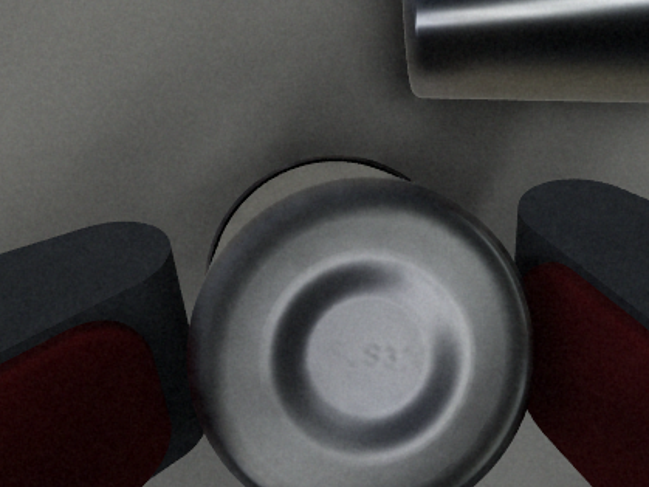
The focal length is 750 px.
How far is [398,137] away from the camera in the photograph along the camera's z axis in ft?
0.679

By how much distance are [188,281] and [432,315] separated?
0.420 ft

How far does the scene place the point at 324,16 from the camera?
0.677 feet

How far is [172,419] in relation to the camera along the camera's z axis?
11.8 centimetres

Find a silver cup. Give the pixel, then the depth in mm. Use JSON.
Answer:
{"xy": [389, 362], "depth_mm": 99}

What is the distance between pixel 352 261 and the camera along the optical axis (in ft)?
0.318

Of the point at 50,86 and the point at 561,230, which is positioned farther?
the point at 50,86

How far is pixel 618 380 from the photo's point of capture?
94 mm

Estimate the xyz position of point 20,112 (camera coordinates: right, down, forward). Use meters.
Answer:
(-0.084, -0.037, 0.216)

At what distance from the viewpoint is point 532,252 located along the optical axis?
10.8 centimetres

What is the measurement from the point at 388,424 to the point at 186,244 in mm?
127

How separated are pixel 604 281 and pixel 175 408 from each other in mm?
66

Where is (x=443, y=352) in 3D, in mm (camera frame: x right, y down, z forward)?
(16, 14, 99)

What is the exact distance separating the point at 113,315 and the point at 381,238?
37mm

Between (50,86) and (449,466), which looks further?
(50,86)

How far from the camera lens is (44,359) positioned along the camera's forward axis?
0.314 ft

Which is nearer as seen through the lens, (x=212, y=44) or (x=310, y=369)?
(x=310, y=369)

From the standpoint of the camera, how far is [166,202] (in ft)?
0.702
